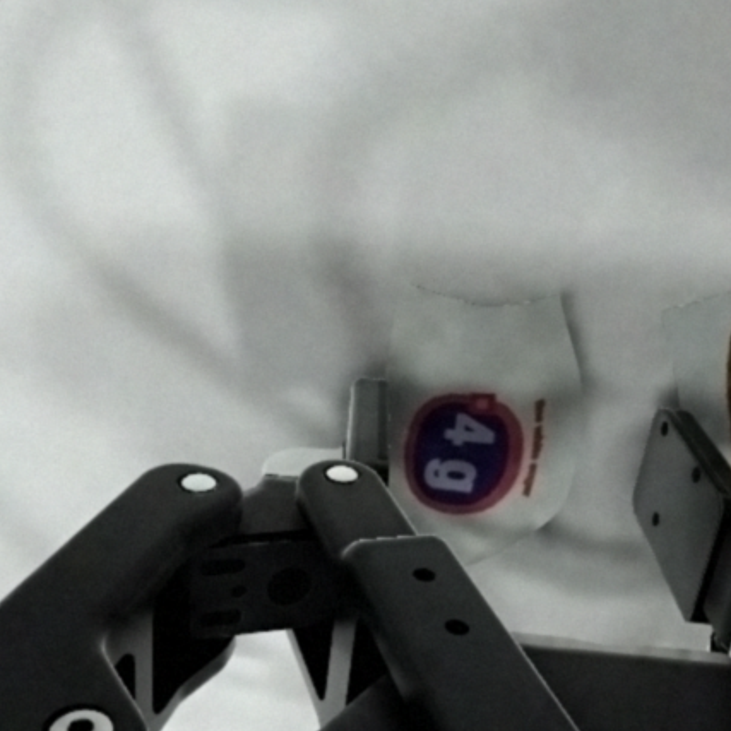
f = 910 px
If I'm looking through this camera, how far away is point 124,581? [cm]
~9.7 cm.
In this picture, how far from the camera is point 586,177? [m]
~0.155 m.
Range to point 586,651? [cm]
~9.8 cm.
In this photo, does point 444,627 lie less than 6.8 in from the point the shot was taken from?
Yep.
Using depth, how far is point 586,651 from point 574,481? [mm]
~80 mm.
